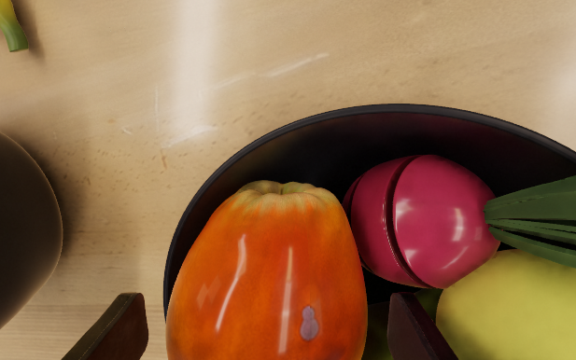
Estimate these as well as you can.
The range from the camera to the magenta vegetable near 437,191 is 4 in.
Seen from the camera, the spot at 553,224 lies at a depth of 3 in.
Comparing the spot at 561,339 with the spot at 406,60, the object at greater depth is the spot at 406,60.
Taking depth into account, the magenta vegetable near 437,191 and the spot at 561,339 are 2 in apart.
In the real scene, the spot at 553,224 and the spot at 426,45 are separated by 4 in, point to point.
